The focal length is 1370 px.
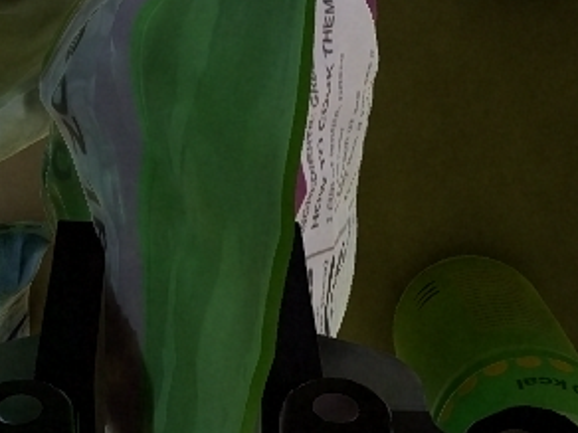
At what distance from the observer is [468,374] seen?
49.1 cm

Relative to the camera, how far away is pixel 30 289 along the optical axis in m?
0.62

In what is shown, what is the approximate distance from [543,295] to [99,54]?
0.48 meters

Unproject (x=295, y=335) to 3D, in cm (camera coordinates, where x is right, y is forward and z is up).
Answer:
(0.1, 16.5, -1.4)

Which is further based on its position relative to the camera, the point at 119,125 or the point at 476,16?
the point at 476,16

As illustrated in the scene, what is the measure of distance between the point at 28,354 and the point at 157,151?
1.22 inches

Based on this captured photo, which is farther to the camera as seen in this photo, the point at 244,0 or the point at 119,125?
the point at 119,125

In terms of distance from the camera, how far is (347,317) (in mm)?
627

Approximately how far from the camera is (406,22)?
59.2 cm

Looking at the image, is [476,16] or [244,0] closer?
[244,0]

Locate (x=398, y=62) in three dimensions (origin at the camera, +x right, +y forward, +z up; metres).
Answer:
(0.047, 0.596, 0.067)

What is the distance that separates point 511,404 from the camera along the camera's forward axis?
1.534 ft

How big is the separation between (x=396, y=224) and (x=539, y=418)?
0.47 m

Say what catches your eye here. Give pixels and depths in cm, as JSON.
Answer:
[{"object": "food pouch", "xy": [256, 133], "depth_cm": 12.8}]

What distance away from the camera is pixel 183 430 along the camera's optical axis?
0.479 feet

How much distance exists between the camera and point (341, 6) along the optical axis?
0.655ft

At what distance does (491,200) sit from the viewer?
61.4 centimetres

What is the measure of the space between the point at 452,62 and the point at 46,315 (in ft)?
1.48
